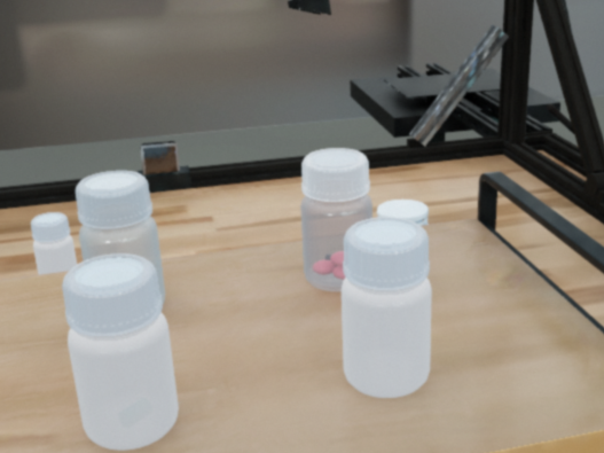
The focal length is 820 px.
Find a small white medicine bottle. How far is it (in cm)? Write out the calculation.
Location: (106, 375)
Opposite edges: (76, 393), (173, 376)
Apparent size = sqrt((173 - 76)**2 + (393 - 376)**2) = 98 px
Real size ~ 3.3 cm
Depth = focal length * real size / apparent size = 820 * 3.3 / 98 = 27.6 cm
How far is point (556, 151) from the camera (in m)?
1.026
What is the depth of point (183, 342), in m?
0.351
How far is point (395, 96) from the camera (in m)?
1.335
